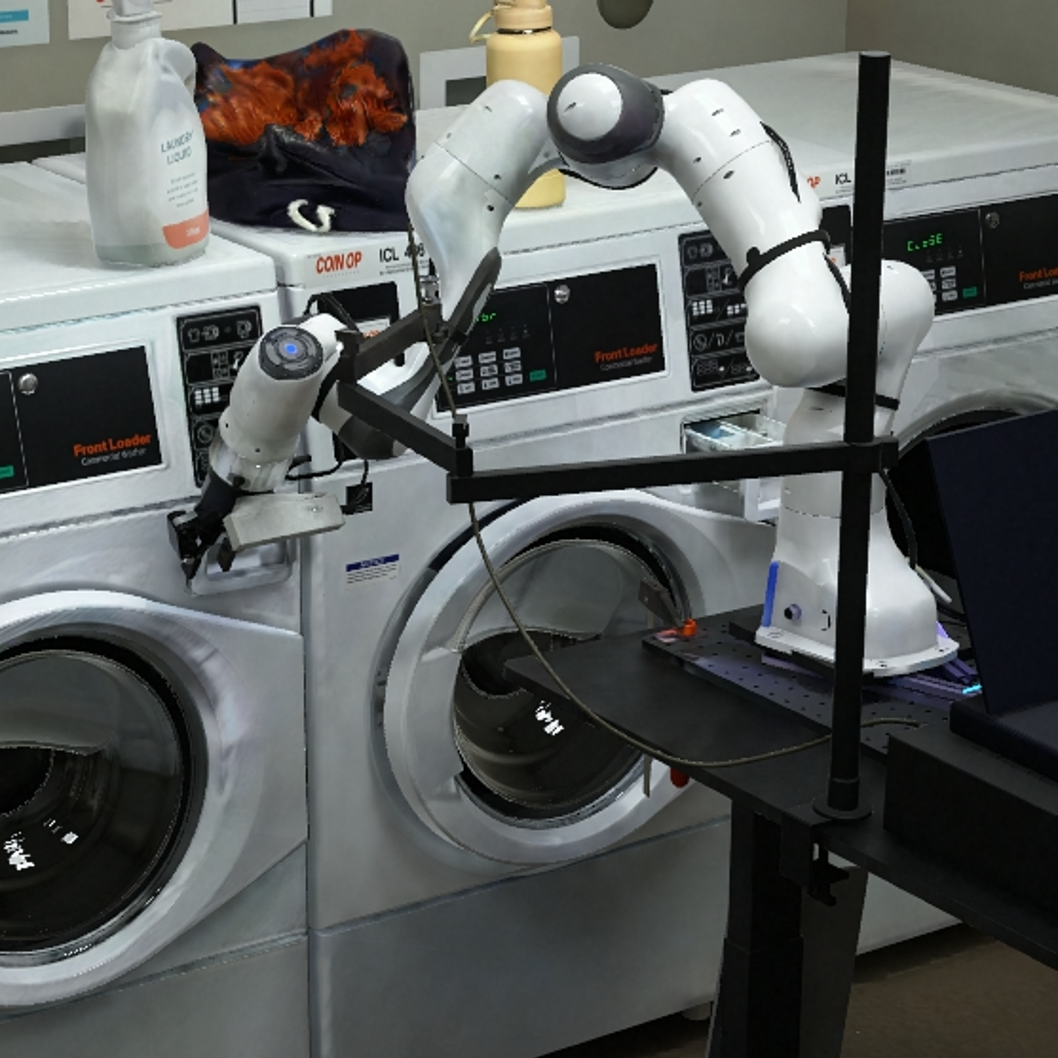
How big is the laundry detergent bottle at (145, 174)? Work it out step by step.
True size ≈ 27.2 cm
Edges: (138, 13), (150, 265)
Apparent size = sqrt((150 - 138)^2 + (265 - 13)^2) = 252 px
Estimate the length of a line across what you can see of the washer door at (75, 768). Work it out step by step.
True size ≈ 47.3 cm
Edges: (75, 591), (75, 997)
Apparent size = 997 - 591 = 406 px
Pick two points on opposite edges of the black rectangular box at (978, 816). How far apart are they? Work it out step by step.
True size ≈ 10.8 cm
Edges: (953, 865), (1008, 760)
Apparent size = sqrt((1008 - 953)^2 + (865 - 760)^2) = 119 px
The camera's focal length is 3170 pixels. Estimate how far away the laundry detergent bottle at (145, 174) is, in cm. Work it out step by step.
Distance = focal length * true size / apparent size = 3170 * 27.2 / 252 = 342.2 cm
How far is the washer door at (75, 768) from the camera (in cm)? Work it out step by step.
Distance = focal length * true size / apparent size = 3170 * 47.3 / 406 = 369.3 cm
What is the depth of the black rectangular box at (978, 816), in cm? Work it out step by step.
Distance = focal length * true size / apparent size = 3170 * 10.8 / 119 = 287.7 cm
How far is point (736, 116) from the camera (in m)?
3.27
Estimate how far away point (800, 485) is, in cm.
328.6
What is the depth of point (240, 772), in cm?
361.1
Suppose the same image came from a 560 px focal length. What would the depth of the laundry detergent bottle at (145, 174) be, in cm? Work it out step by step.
Distance = focal length * true size / apparent size = 560 * 27.2 / 252 = 60.4 cm
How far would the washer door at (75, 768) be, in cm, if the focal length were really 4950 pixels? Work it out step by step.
Distance = focal length * true size / apparent size = 4950 * 47.3 / 406 = 576.7 cm
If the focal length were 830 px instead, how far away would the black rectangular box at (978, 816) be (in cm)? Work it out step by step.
Distance = focal length * true size / apparent size = 830 * 10.8 / 119 = 75.3 cm
